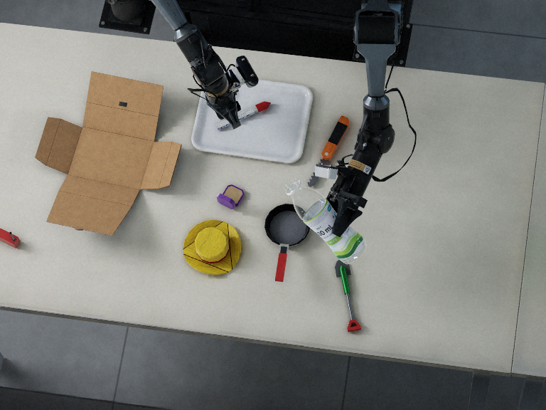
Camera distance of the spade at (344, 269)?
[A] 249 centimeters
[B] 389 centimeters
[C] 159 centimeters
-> [B] 389 centimeters
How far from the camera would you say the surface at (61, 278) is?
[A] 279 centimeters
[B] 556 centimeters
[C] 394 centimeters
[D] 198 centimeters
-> [C] 394 centimeters
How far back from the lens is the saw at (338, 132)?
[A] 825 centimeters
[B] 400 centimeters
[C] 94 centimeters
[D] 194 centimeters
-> [B] 400 centimeters
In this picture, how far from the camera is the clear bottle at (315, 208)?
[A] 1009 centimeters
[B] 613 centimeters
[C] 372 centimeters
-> [C] 372 centimeters
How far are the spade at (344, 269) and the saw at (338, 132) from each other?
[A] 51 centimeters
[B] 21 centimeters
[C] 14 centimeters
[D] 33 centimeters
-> [D] 33 centimeters
